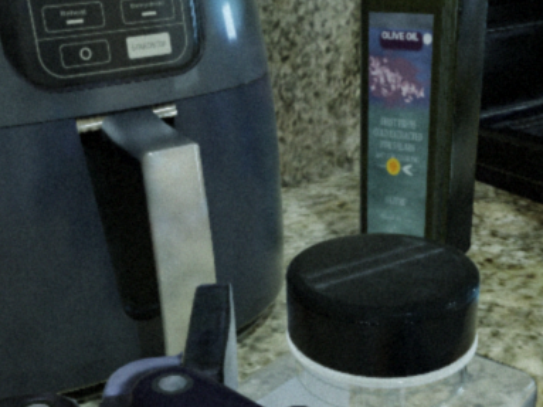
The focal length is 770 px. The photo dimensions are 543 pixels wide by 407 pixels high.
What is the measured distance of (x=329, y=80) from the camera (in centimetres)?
78.9

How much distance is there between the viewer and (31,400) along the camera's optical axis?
10.7 centimetres

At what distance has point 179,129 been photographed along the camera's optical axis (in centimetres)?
40.8

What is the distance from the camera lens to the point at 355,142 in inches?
32.62

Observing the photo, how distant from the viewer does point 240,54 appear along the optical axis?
1.417 ft

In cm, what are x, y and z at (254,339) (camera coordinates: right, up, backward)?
(-1.1, -9.1, -51.0)

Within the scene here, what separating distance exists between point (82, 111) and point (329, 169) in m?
0.47

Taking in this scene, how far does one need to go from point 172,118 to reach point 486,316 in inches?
10.33

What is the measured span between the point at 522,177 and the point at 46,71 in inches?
20.01

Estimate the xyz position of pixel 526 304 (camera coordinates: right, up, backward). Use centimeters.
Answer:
(18.1, -7.1, -53.9)

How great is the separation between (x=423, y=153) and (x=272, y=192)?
0.424 ft

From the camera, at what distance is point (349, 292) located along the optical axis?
0.666 ft

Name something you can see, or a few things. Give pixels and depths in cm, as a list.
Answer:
- dark bottle (411, 187): 56.4 cm

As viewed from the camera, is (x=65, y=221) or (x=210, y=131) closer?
(x=65, y=221)

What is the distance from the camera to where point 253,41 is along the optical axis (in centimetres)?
44.6

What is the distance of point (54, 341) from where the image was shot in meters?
0.41
